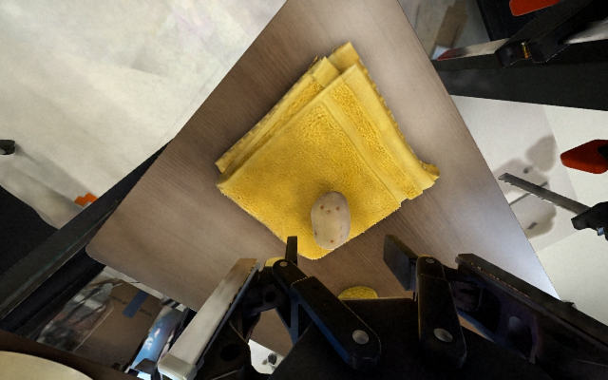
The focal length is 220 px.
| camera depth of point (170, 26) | 74.6 centimeters. |
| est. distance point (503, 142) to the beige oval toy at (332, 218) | 117.4 centimeters. |
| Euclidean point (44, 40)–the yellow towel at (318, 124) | 117.6 centimeters. |
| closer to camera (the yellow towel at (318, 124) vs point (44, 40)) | The yellow towel at (318, 124). |
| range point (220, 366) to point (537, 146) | 143.2 centimeters. |
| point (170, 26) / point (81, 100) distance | 47.5 centimeters. |
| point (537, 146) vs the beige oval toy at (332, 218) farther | Point (537, 146). |
